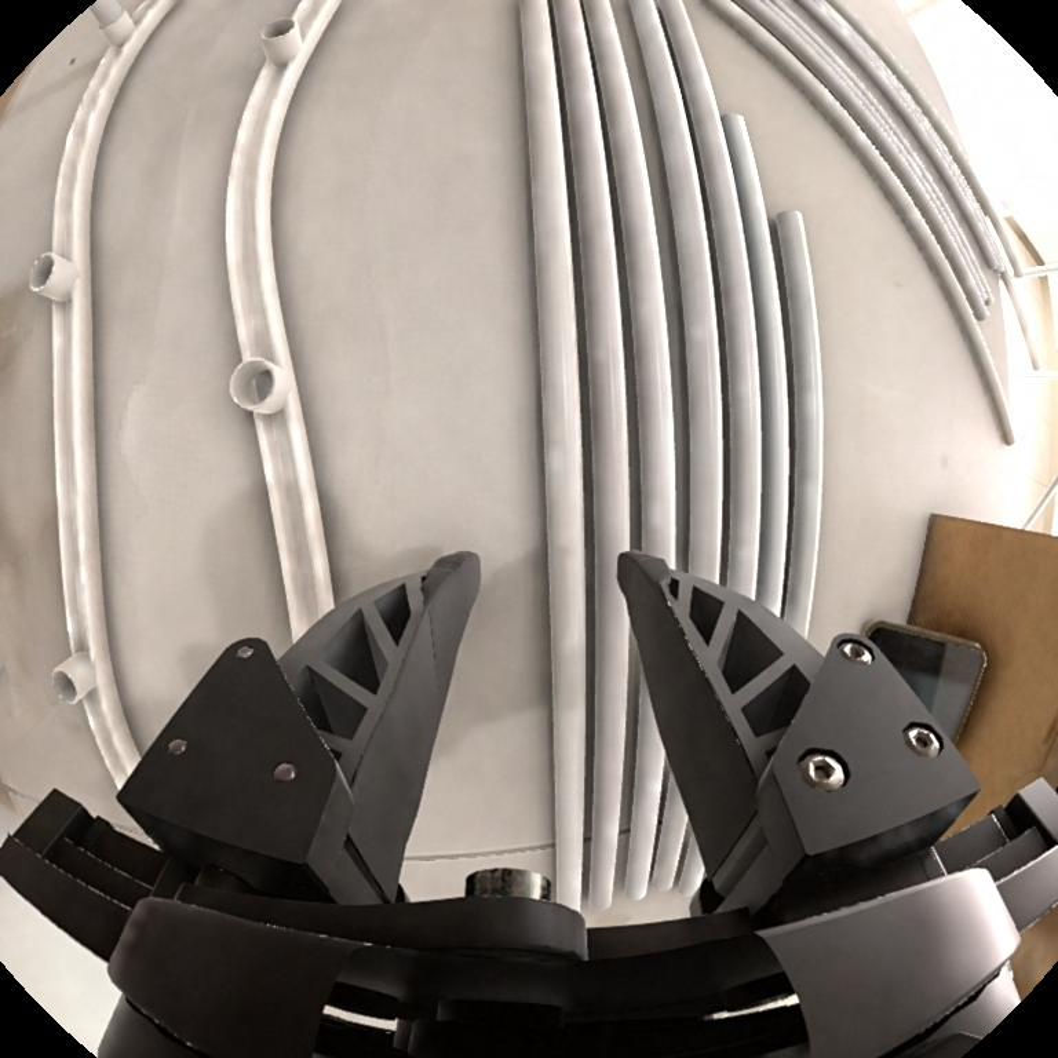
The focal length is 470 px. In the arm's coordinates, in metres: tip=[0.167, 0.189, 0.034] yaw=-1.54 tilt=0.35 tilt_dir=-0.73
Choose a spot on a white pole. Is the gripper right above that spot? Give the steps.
White pole: at (734, 247)
Going straight down, the gripper lands at: (511, 550)
Offset right in the picture ~ 0.087 m
Offset up in the picture ~ 0.114 m
Picture right, in the arm's axes = (cos(yaw), sin(yaw)) = (cos(-1.54), sin(-1.54)) = (0.031, -1.000)
Picture up, in the arm's axes = (-sin(yaw), cos(yaw)) = (1.000, 0.031)
Move = offset right * picture right + offset up * picture up = 0.087 * (0.031, -1.000) + 0.114 * (1.000, 0.031) = (0.117, -0.083) m
New position = tip + move = (0.167, 0.189) + (0.117, -0.083) = (0.284, 0.106) m
Distance to move = sqrt(0.117**2 + (-0.083)**2) = 0.143 m
Lined up (within 0.02 m)? 0.143 >= 0.02, so no
